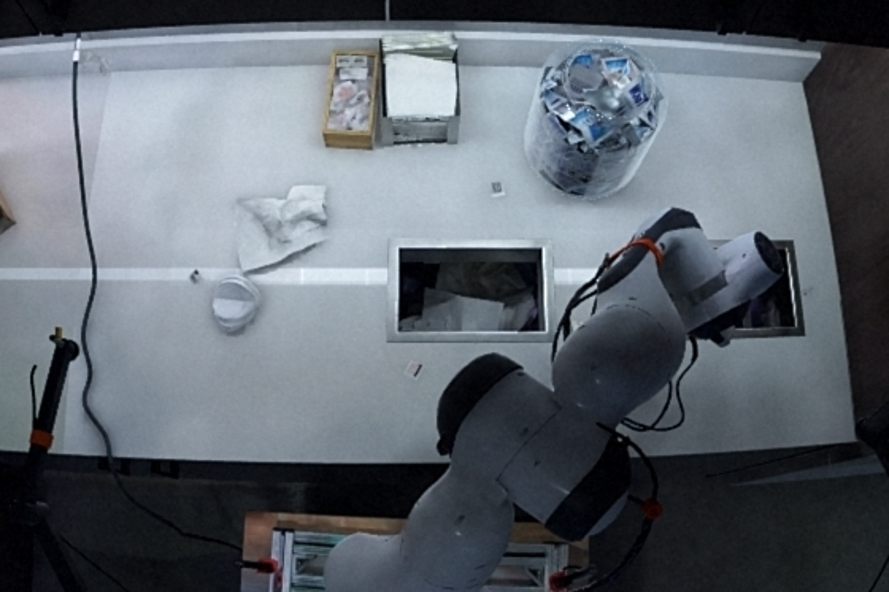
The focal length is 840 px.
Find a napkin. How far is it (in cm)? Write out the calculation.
Pixel: (432, 97)
Edges: (387, 84), (457, 84)
Size in the image = 457 - 387 = 70 px
Real size ≈ 12.2 cm
Distance from the camera = focal length · real size / size in the image = 840 · 12.2 / 70 = 146.4 cm
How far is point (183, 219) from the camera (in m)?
1.468
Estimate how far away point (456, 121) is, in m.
1.442
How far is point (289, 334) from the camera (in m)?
1.408
